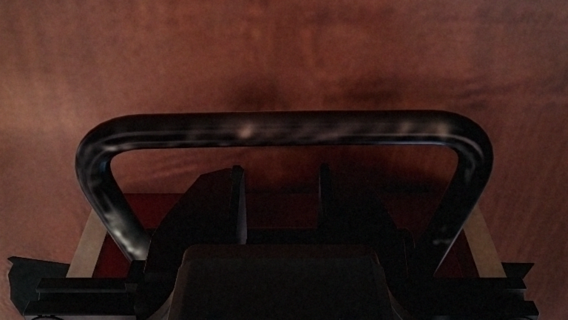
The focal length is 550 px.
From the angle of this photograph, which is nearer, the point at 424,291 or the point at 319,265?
the point at 319,265

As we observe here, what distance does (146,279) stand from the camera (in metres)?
0.102

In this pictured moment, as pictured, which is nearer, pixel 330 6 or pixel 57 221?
pixel 330 6

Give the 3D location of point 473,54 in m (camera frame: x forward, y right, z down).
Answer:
(0.160, 0.055, -0.031)

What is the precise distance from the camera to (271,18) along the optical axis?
0.502 feet

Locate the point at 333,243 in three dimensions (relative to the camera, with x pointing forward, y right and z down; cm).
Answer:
(10.9, 1.0, 1.6)

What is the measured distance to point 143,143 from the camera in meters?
0.124

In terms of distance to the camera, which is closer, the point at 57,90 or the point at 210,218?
the point at 210,218

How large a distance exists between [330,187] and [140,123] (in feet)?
0.151

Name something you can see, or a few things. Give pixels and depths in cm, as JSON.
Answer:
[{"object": "black drawer handle", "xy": [426, 222], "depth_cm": 18.3}]

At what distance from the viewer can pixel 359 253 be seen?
0.076 meters

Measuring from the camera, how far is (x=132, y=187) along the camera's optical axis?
194 millimetres

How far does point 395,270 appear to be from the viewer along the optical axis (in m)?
0.102

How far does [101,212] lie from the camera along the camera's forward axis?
0.136 meters

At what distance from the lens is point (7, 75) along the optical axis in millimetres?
165

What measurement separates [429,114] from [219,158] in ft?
0.270
